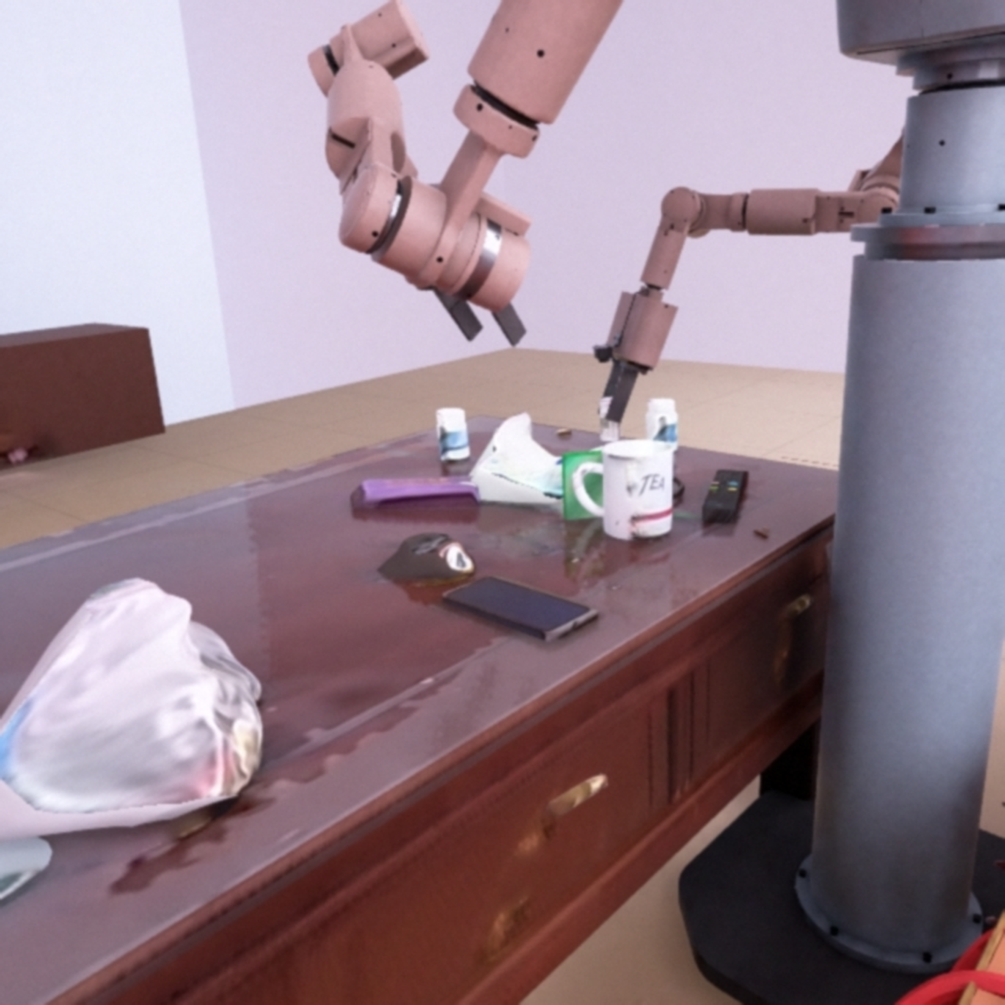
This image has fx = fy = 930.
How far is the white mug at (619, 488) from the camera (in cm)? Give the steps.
Real size ≈ 11.3 cm
Edge pixels: (573, 488), (671, 490)
Size in pixels = √((671 - 573)² + (490 - 488)²) = 98 px
Distance = focal length × real size / size in pixels = 930 × 11.3 / 98 = 107.2 cm
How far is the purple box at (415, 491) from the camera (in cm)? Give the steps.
Real size ≈ 16.7 cm
Edge pixels: (354, 491), (478, 491)
Size in pixels = 478 - 354 = 124 px
Distance = focal length × real size / size in pixels = 930 × 16.7 / 124 = 125.2 cm
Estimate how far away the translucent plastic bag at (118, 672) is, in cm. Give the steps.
Real size ≈ 16.6 cm
Edge pixels: (108, 585), (138, 824)
Size in pixels = √((138 - 108)² + (824 - 585)²) = 241 px
Distance = focal length × real size / size in pixels = 930 × 16.6 / 241 = 64.1 cm
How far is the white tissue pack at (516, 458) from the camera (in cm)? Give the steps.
Real size ≈ 12.0 cm
Edge pixels: (516, 414), (516, 502)
Size in pixels = 502 - 414 = 88 px
Distance = focal length × real size / size in pixels = 930 × 12.0 / 88 = 126.8 cm
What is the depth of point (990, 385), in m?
0.846
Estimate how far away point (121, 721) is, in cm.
61.4
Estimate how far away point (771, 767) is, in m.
1.357
